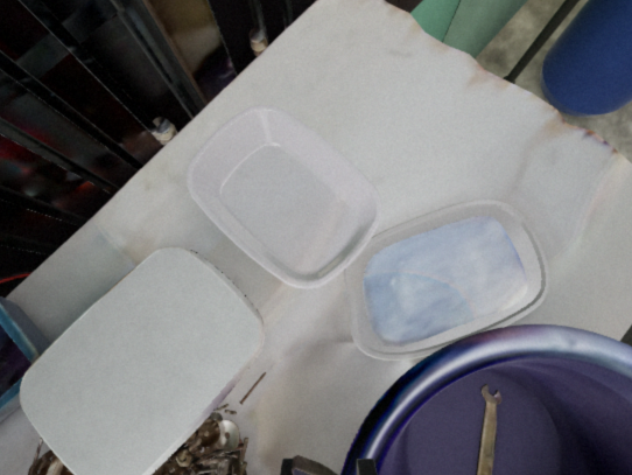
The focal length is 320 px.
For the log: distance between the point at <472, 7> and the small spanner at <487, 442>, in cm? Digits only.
134

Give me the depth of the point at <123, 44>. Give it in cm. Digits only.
37

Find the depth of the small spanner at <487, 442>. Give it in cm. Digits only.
33

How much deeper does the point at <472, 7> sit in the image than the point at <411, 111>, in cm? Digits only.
69

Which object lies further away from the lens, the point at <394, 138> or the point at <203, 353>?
point at <394, 138>

